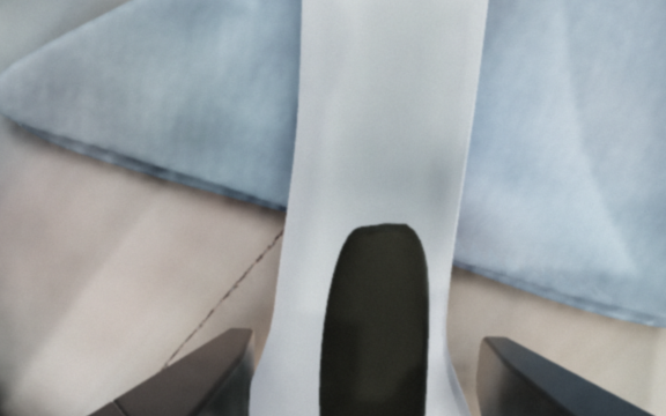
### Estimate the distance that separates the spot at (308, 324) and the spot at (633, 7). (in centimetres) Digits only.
7.3

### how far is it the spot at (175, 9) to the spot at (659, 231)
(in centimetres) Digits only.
9.1

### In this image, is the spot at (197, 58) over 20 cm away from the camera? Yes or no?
no

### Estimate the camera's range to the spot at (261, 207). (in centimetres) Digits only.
12.0

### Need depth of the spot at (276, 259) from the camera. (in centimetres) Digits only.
12.3

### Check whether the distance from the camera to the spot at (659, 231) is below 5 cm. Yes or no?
no

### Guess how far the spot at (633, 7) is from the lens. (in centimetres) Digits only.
10.5

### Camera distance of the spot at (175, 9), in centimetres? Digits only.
10.3

